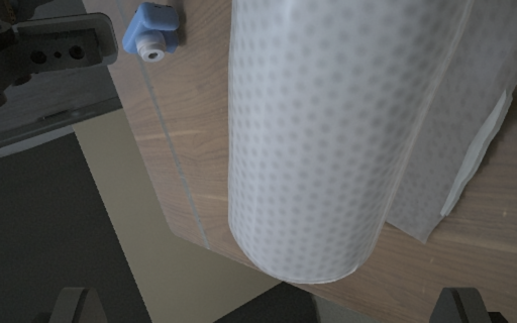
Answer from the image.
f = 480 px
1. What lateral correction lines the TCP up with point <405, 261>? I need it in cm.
right 12.2
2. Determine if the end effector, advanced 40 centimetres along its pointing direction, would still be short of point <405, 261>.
Nope.
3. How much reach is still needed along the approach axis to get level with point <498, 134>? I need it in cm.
15.5
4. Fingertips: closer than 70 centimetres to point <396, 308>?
Yep.
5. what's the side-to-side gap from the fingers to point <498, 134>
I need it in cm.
right 14.1
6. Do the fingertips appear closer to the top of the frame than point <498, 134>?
Nope.
